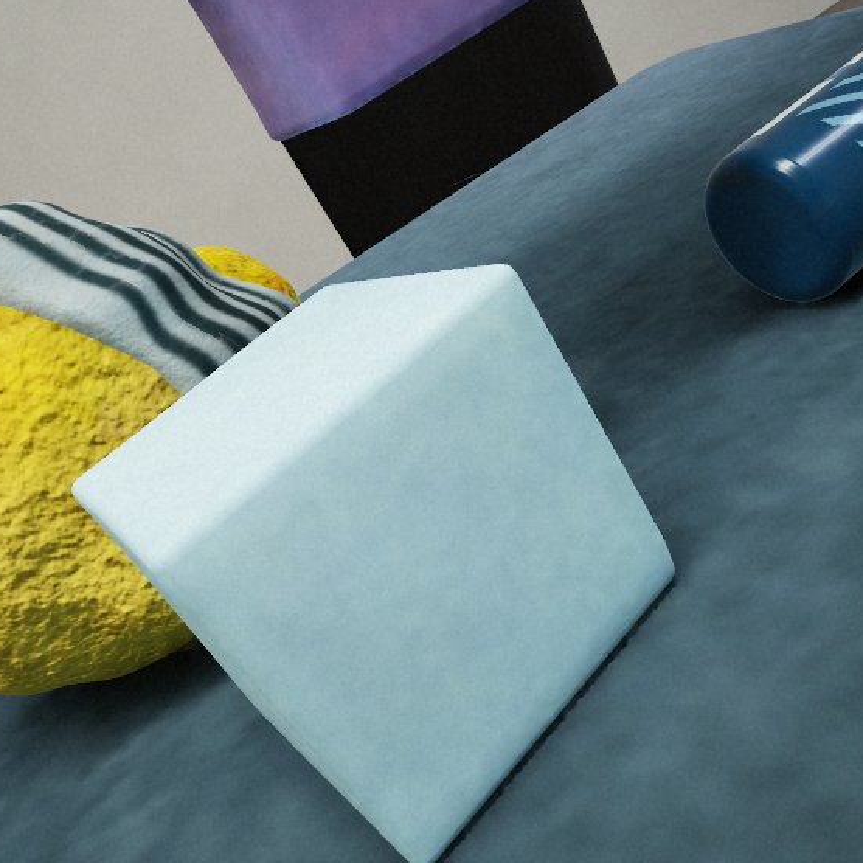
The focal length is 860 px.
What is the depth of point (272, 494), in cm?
11.6
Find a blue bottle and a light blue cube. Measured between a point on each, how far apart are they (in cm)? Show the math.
Blue bottle: pixel (804, 179), depth ≈ 19.9 cm
Light blue cube: pixel (354, 444), depth ≈ 12.2 cm
Difference across the image ≈ 11.0 cm
Depth difference = 19.9 − 12.2 = 7.7 cm
Straight-line distance = √(difference across the image² + depth difference²) = √(11.0² + 7.7²) = 13.4 cm
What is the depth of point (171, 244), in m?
0.23
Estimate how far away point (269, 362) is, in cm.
16.1
